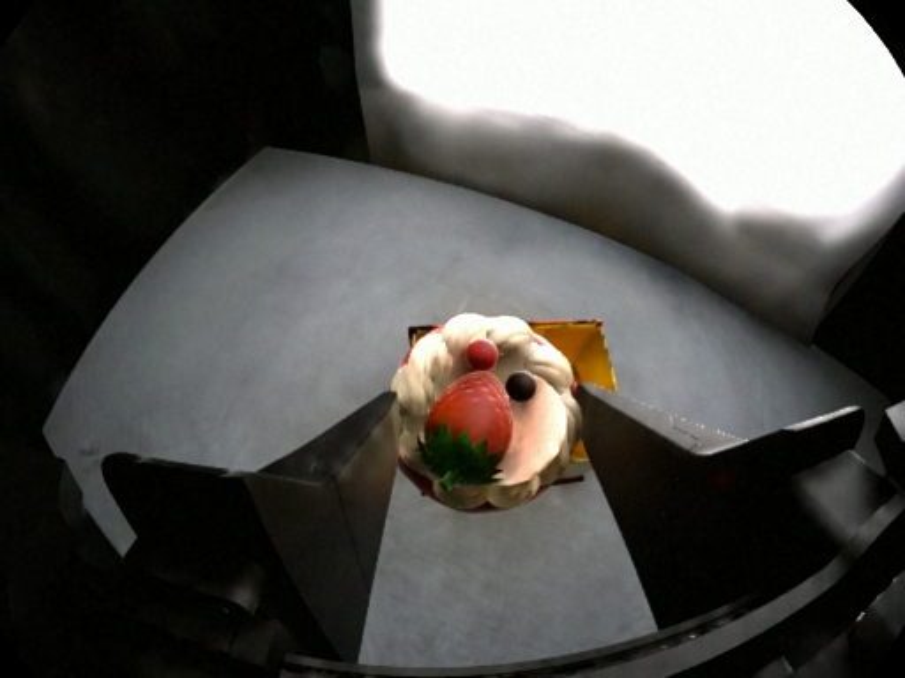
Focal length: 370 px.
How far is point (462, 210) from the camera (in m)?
0.444
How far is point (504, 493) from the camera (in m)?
0.093
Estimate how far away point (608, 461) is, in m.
0.085
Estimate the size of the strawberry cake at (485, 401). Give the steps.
Real size ≈ 5.8 cm
Opposite edges: (475, 314), (498, 511)
Size in pixels = √((498 − 475)² + (511 − 314)²) = 198 px
